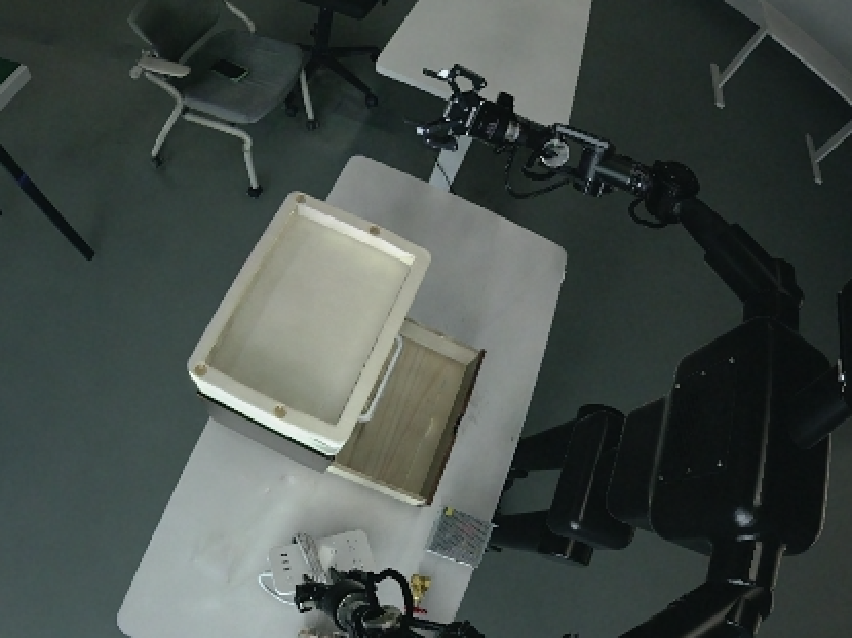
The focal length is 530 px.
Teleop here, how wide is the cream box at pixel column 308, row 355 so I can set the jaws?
0.251 m
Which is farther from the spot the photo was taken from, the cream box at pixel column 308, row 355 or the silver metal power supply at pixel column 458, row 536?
the silver metal power supply
